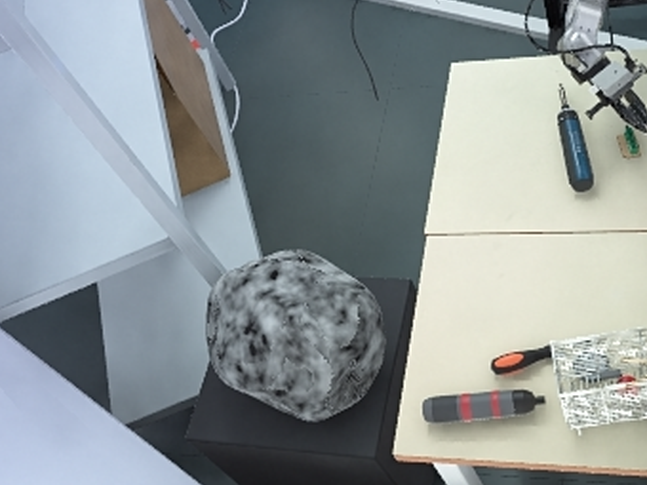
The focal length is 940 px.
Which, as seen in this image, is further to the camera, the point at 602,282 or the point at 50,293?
the point at 50,293

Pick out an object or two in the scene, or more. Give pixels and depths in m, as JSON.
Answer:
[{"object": "electric screwdriver", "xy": [575, 143], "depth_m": 1.569}]

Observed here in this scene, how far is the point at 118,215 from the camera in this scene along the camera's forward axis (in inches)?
75.04

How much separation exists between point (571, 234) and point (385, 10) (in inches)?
70.03

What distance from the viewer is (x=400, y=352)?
1.947 m

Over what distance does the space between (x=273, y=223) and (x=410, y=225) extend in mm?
421

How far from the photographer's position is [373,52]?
9.926 ft

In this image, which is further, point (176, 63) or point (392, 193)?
point (392, 193)

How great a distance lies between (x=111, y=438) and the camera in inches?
28.06

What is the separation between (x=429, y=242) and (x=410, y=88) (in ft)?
4.491

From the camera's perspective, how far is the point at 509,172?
1632mm

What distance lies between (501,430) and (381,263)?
47.59 inches

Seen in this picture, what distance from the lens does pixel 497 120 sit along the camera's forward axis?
1703 mm

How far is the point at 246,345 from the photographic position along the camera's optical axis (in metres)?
1.775

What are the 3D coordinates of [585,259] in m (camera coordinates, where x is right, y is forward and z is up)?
(0.420, 1.490, -0.028)

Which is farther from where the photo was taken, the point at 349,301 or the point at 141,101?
the point at 141,101

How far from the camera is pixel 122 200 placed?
1.926 metres

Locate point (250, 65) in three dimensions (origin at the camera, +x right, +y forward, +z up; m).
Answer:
(-0.247, 3.181, 0.598)
